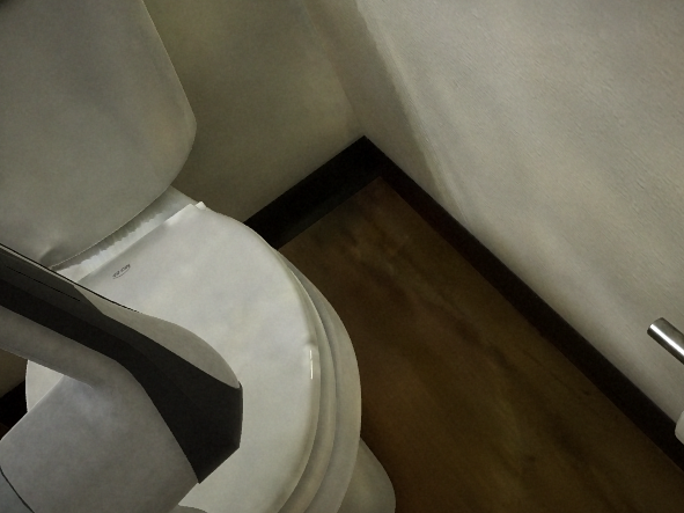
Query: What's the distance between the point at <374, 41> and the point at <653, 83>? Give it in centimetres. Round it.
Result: About 56 cm.
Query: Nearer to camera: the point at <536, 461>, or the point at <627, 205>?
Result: The point at <627, 205>.
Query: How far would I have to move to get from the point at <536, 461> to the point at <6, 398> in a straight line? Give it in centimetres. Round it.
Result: About 100 cm.
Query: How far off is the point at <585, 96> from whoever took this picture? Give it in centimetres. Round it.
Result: About 62 cm.
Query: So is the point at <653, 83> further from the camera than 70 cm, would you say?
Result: No.
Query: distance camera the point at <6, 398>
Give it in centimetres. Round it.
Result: About 142 cm.
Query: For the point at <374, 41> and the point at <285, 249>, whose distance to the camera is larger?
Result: The point at <285, 249>.
